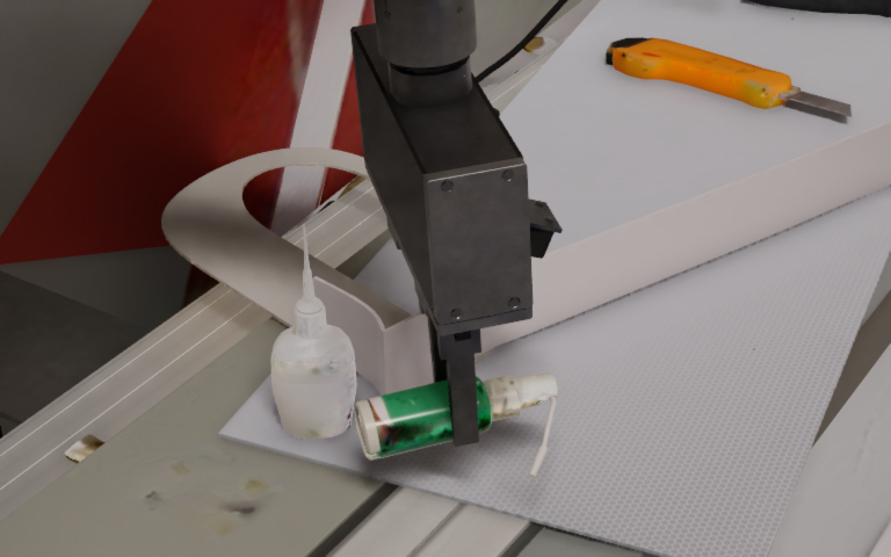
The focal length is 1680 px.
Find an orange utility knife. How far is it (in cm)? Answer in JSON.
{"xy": [639, 57], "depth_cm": 128.9}
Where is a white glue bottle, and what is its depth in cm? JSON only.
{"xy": [324, 357], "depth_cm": 88.7}
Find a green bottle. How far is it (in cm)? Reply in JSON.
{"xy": [414, 431], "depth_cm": 82.5}
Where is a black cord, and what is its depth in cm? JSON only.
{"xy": [526, 41], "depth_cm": 150.5}
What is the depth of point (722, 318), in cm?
101.6
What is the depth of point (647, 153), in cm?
119.5
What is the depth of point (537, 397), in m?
0.843
